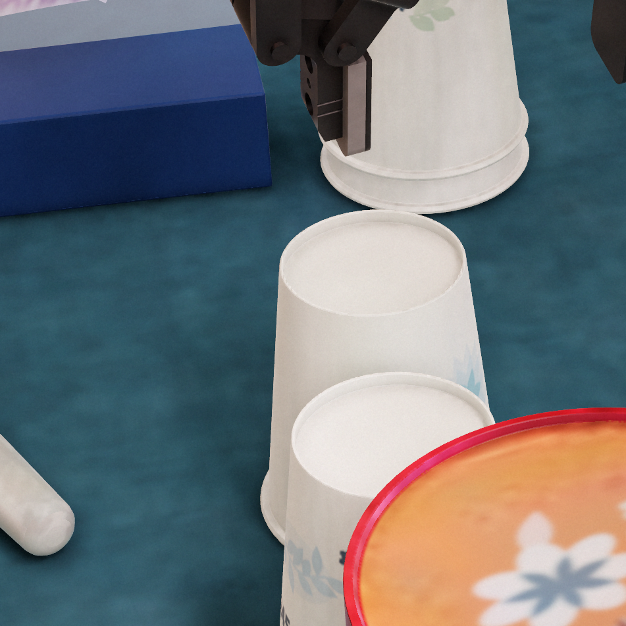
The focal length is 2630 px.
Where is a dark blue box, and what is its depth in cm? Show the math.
Location: (171, 139)
Endpoints: (52, 45), (70, 209)
Apparent span = √((70 - 52)² + (209 - 45)²) = 165 px
Actual span ≈ 6.2 cm
Depth = focal length · actual span / apparent span = 2630 · 6.2 / 165 = 98.8 cm
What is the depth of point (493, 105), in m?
0.906
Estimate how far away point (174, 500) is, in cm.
79.8
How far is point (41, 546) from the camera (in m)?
0.772
